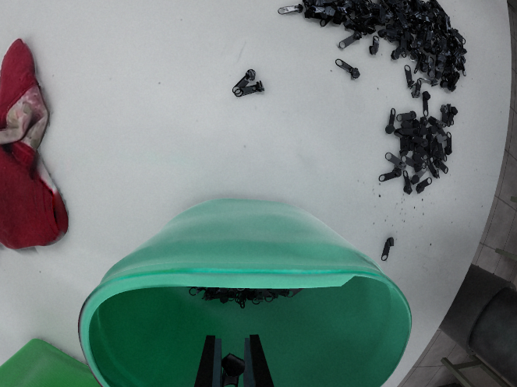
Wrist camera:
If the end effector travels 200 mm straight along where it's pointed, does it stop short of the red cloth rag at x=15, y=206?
no

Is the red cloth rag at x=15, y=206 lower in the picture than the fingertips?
No.

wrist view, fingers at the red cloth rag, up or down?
Up, in the camera frame.

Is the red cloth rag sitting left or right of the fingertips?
Left, that's it.

